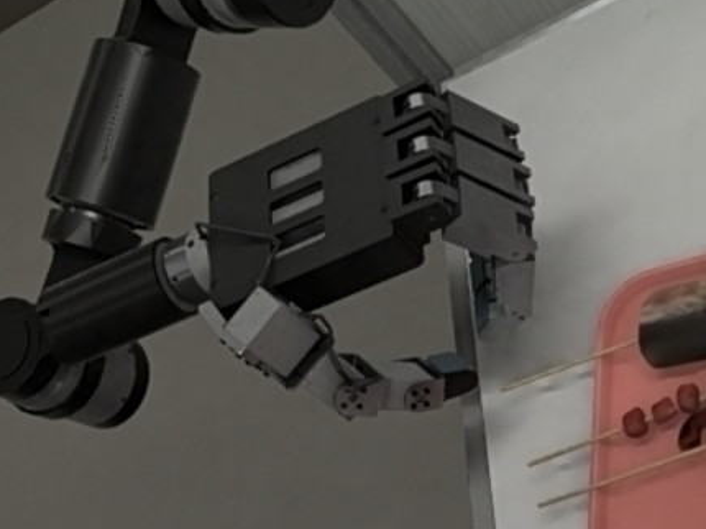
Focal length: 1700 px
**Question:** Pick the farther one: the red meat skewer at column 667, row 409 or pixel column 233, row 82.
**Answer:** Pixel column 233, row 82

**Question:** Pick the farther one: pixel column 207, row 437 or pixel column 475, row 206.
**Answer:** Pixel column 207, row 437

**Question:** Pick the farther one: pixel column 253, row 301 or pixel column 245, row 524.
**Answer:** Pixel column 245, row 524

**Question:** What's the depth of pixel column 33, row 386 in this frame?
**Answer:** 1046mm

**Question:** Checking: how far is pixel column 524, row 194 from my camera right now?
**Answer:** 951mm

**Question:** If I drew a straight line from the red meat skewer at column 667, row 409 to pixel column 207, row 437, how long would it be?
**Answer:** 1476mm

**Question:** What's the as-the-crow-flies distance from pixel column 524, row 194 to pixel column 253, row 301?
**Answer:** 163mm

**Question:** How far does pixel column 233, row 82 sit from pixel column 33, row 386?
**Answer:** 1827mm

